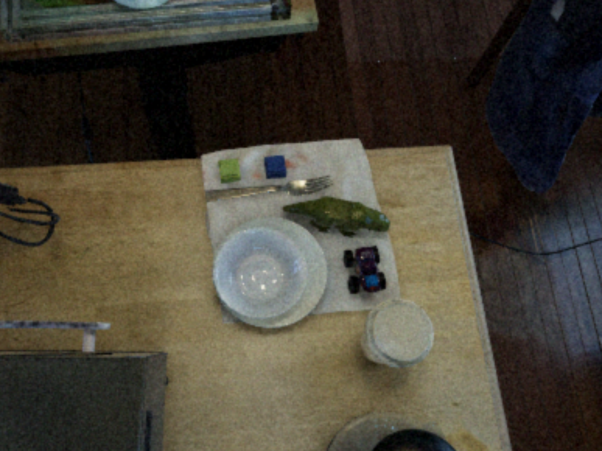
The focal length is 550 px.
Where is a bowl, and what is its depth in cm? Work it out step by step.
Position in the image: (245, 276)
Opposite edges: (213, 272), (308, 272)
Size in pixels = 308 - 213 = 95 px
Physical size ~ 13.8 cm
Distance from the camera = focal length * physical size / size in pixels = 550 * 13.8 / 95 = 79.9 cm
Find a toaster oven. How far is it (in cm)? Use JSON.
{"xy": [55, 423], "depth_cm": 57.5}
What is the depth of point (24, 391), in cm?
58.2
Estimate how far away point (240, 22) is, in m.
1.025
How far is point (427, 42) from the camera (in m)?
2.083
